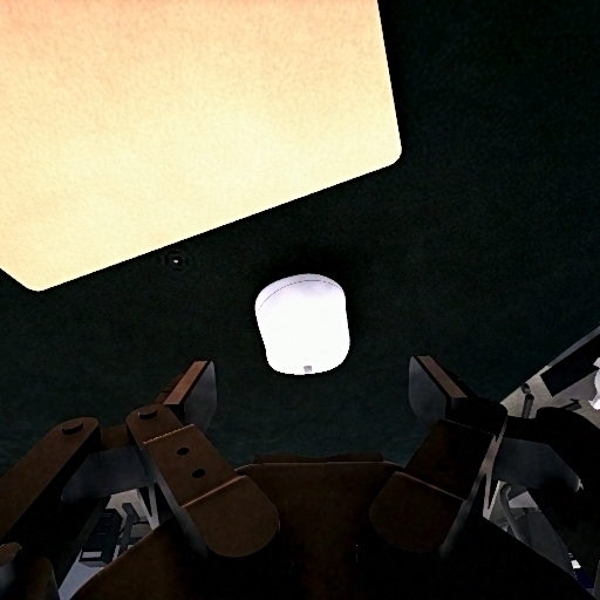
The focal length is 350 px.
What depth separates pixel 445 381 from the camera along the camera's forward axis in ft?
0.392

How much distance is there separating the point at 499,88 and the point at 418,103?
33mm

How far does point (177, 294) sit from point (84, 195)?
3.19 inches

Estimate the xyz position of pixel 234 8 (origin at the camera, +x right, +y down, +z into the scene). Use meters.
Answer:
(-0.022, -0.097, 0.117)

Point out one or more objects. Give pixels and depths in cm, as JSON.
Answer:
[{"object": "white mouse", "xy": [288, 320], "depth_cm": 20.7}]

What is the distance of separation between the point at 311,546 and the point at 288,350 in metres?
0.165

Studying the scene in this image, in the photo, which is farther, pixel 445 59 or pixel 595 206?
pixel 595 206

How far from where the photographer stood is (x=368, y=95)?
13.8 centimetres

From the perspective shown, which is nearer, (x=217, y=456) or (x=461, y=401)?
(x=217, y=456)

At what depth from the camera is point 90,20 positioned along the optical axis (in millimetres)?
117

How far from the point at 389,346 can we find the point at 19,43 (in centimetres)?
26.5

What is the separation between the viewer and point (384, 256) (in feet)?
0.694

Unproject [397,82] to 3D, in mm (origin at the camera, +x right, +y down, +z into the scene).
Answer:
(40, -88, 143)

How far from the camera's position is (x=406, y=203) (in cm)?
18.5

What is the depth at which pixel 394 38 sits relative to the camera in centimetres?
13.2

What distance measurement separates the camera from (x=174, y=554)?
6.0 cm

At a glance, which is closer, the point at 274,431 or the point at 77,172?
the point at 77,172

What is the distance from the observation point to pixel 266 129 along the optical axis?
14.6 centimetres
